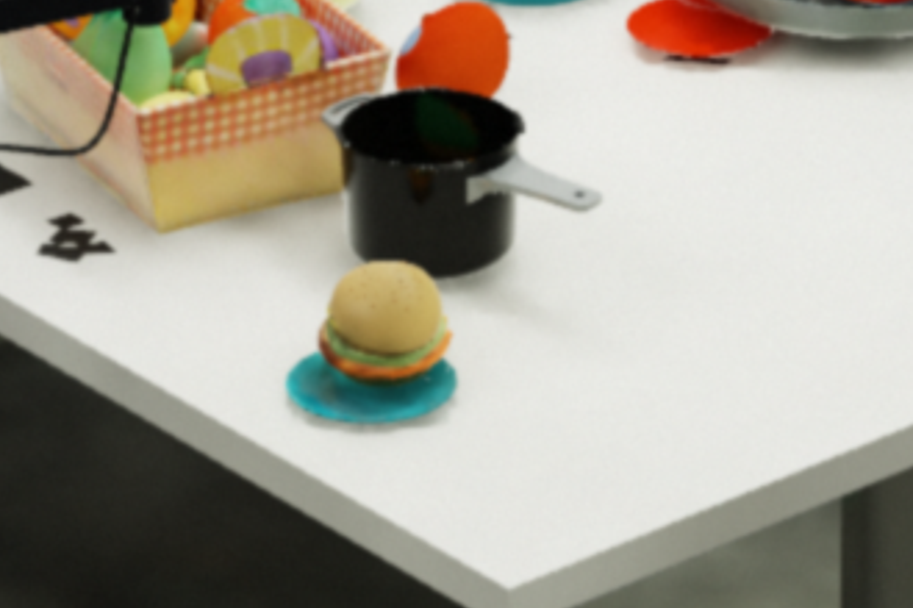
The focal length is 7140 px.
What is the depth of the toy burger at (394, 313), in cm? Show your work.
Real size ≈ 7.7 cm
Edges: (338, 370), (431, 278)
Apparent size = √((431 - 338)² + (370 - 278)²) = 131 px
Depth = focal length · real size / apparent size = 7140 · 7.7 / 131 = 419.7 cm
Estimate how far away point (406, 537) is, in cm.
410.2
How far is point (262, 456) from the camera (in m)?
4.20
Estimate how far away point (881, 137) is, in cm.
458.6
